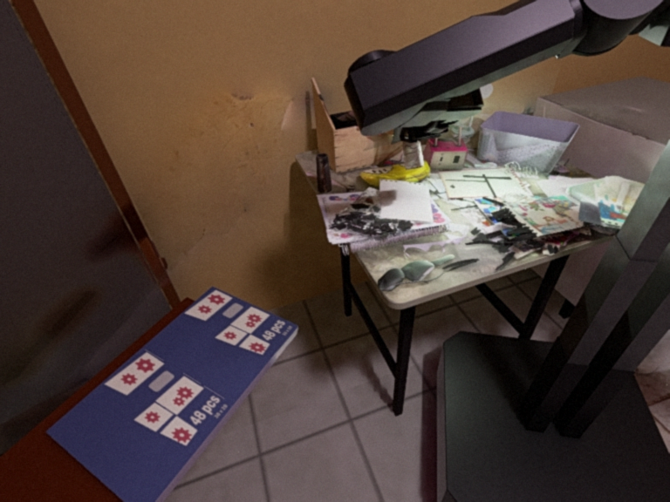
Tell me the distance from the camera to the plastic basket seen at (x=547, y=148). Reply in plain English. It's roughly 106.7 cm from the lens.
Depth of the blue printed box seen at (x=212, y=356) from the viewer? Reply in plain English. 79.5 cm.
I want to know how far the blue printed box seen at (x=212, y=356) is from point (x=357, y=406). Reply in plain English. My estimate is 81.1 cm.
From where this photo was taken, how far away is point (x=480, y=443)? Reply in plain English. 107.0 cm from the camera.
